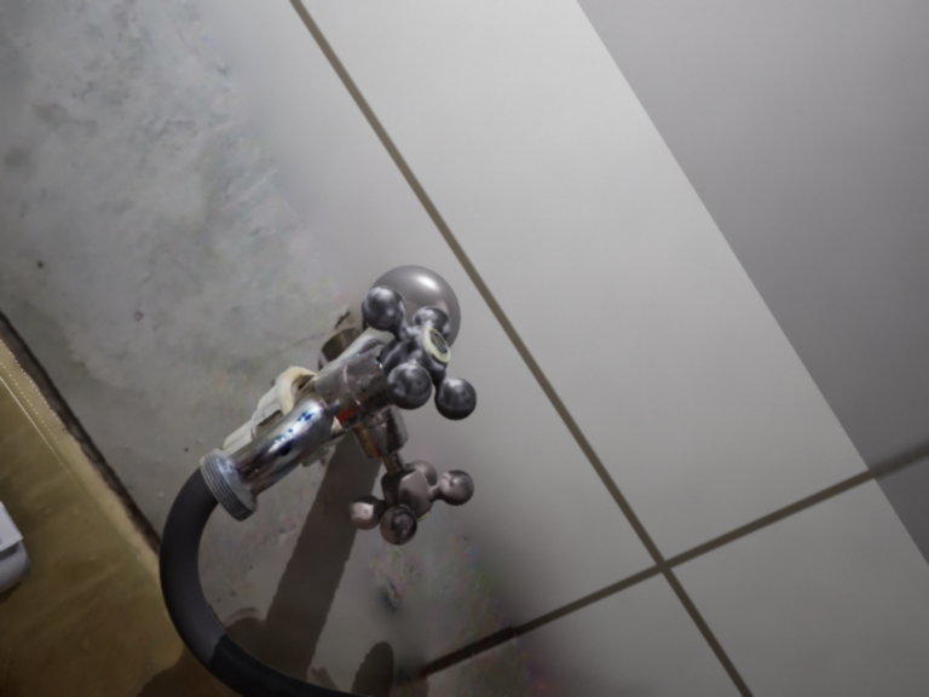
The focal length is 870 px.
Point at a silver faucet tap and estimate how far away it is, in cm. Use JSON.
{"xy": [250, 468], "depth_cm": 29.7}
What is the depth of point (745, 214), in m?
0.38
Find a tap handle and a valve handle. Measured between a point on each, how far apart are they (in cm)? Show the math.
Tap handle: pixel (409, 367), depth: about 29.2 cm
Valve handle: pixel (398, 506), depth: about 36.0 cm
Difference in the image plane: about 6.0 cm
Depth difference = 36.0 - 29.2 = 6.8 cm
Straight-line distance = sqrt(difference in the image plane^2 + depth difference^2) = sqrt(6.0^2 + 6.8^2) = 9.1 cm
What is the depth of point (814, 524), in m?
0.41
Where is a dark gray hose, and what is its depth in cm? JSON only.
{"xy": [173, 545], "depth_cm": 39.8}
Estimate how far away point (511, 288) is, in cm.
42.2
